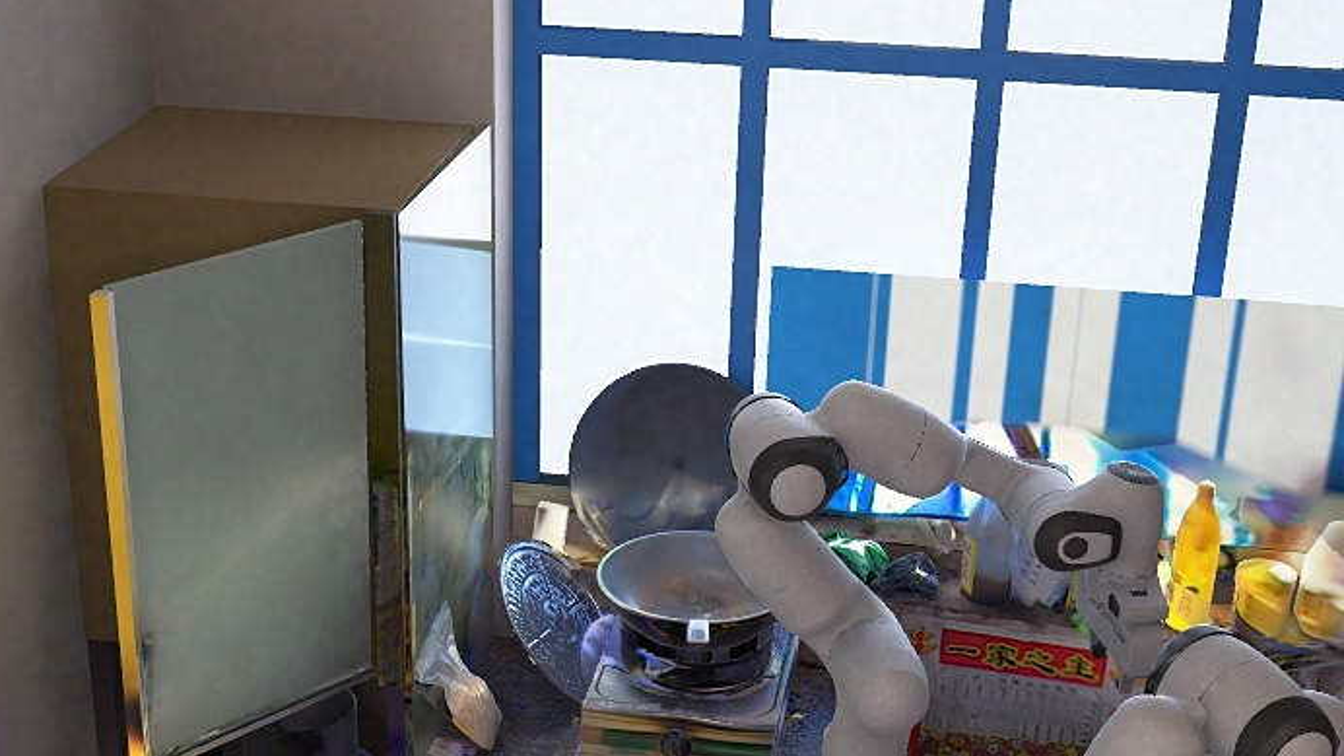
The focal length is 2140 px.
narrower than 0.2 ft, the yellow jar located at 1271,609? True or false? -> false
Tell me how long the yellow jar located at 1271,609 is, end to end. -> Around 0.4 ft long.
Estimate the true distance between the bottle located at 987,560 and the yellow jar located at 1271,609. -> Straight line: 1.4 ft.
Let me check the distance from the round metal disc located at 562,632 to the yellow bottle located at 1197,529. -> That's roughly 3.3 ft.
